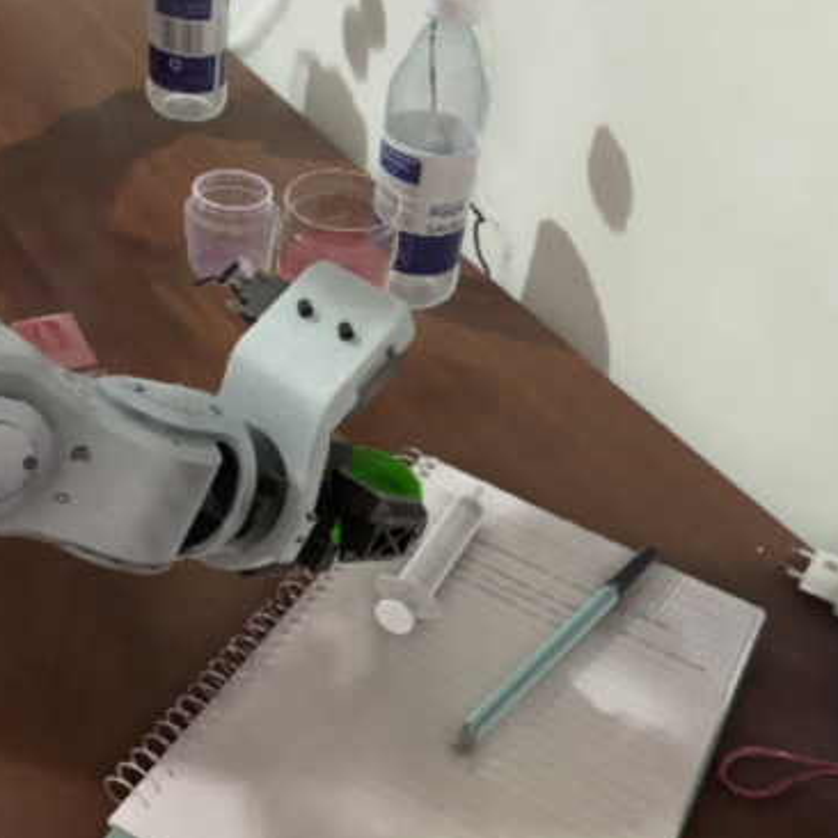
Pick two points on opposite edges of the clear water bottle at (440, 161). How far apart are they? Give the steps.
True size ≈ 6.3 cm
Edges: (380, 153), (478, 166)
Size in pixels = sqrt((478 - 380)^2 + (166 - 153)^2) = 99 px
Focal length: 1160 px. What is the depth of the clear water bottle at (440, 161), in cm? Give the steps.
Depth = focal length * true size / size in pixels = 1160 * 6.3 / 99 = 73.8 cm
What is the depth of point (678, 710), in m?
0.540
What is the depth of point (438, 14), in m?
0.686
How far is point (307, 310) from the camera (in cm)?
43.1
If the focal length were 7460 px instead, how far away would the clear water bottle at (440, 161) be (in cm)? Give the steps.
Depth = focal length * true size / size in pixels = 7460 * 6.3 / 99 = 474.7 cm
